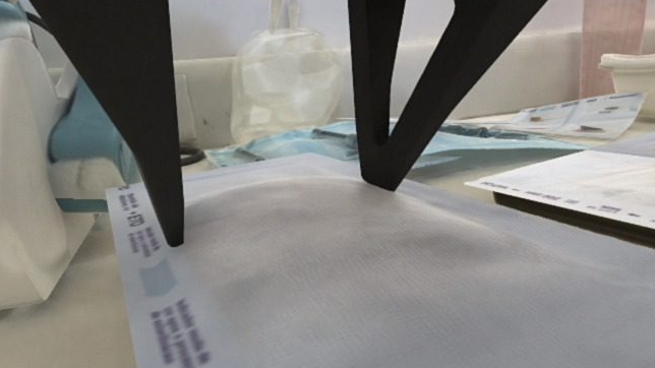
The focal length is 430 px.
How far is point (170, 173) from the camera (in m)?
0.09
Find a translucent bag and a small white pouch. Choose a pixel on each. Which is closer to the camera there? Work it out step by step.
Translucent bag: at (307, 88), depth ≈ 50.0 cm
Small white pouch: at (595, 124), depth ≈ 41.8 cm
Comparison: 41.8 < 50.0
Closer to the camera: small white pouch
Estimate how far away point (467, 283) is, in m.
0.08
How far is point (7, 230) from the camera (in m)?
0.15
